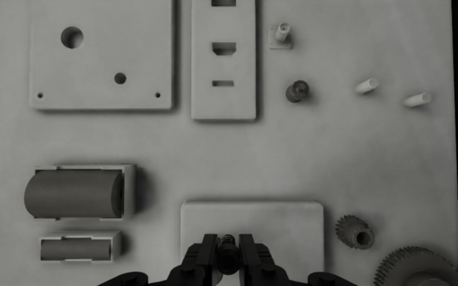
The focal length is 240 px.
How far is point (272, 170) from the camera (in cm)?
18.9
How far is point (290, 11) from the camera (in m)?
0.193
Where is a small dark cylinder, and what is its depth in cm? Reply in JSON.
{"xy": [293, 92], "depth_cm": 17.8}
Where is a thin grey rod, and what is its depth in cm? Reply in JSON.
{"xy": [102, 246], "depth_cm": 17.3}
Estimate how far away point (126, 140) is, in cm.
19.0
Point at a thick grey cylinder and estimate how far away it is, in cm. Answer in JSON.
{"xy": [85, 200], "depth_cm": 15.5}
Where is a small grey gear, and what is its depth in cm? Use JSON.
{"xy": [355, 235], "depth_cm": 16.7}
